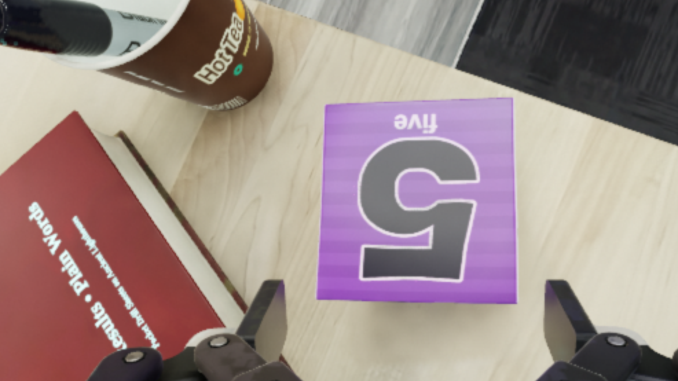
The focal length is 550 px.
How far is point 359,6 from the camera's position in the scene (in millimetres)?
1299

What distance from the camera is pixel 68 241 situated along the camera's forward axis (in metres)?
0.318

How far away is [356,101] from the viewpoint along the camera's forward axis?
322mm

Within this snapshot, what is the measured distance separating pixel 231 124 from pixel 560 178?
0.635ft

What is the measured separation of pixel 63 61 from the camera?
0.247 m

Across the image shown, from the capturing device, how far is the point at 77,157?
1.065ft

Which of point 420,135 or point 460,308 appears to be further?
point 460,308

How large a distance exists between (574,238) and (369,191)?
121 millimetres

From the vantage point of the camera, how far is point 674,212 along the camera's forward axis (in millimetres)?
261

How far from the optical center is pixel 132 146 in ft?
1.176

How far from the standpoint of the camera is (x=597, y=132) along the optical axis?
0.913 ft

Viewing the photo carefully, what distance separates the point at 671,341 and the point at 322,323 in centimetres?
17.9

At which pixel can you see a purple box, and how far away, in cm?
(420,197), 22.0 cm

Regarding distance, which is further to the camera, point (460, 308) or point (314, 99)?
point (314, 99)

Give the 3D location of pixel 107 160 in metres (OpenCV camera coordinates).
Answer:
(-0.123, -0.016, 0.319)

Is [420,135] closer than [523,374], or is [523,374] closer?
[420,135]

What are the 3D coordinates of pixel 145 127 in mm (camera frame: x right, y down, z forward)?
(-118, -39, 361)

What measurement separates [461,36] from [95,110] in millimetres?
987
